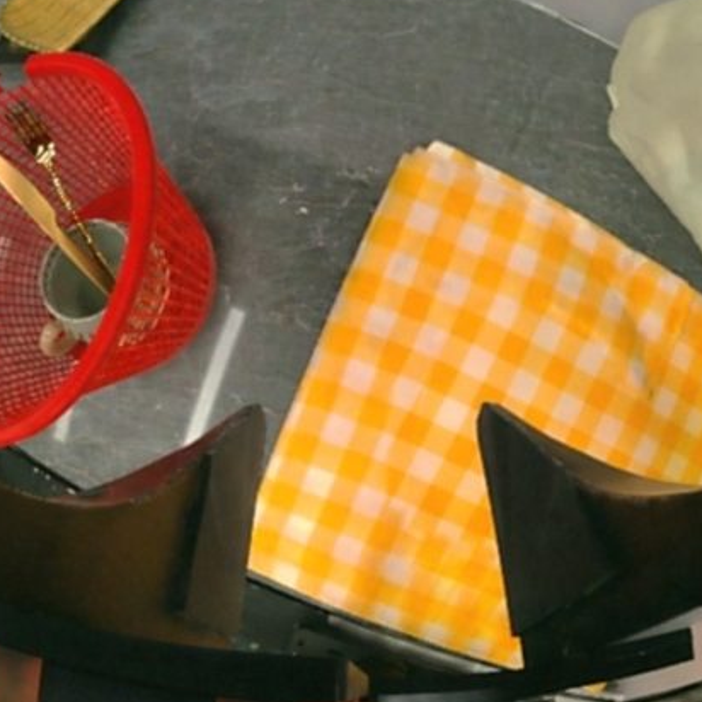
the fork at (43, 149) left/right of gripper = Left
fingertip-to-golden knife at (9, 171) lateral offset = Left: 27.2cm
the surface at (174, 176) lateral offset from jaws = Left: 19.5cm
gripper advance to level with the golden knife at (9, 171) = 20.6cm
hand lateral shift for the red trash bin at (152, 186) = Left: 10.9cm
